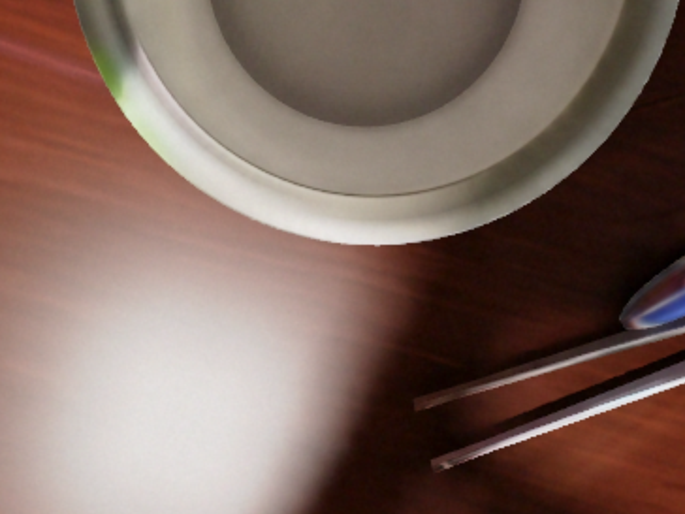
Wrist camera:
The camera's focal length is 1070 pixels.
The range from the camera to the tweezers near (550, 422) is 24.6 cm.
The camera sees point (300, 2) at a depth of 22.9 cm.
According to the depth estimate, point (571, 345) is 24.9 cm from the camera.
